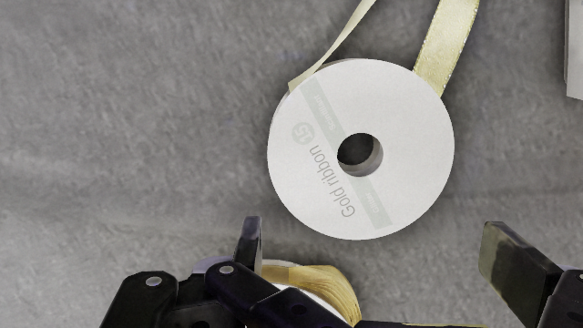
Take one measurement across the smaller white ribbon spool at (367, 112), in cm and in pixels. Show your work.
Real size ≈ 7.4 cm
Endpoints: (282, 98), (451, 126)
Size in pixels = √((451 - 282)² + (126 - 98)²) = 171 px
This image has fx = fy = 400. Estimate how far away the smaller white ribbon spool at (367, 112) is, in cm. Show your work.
Distance from the camera = focal length × real size / size in pixels = 400 × 7.4 / 171 = 17.3 cm
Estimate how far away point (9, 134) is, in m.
0.195
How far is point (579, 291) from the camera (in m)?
0.105
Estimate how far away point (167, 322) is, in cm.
10.2
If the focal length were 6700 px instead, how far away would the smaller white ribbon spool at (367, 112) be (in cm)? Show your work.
Distance from the camera = focal length × real size / size in pixels = 6700 × 7.4 / 171 = 289.9 cm
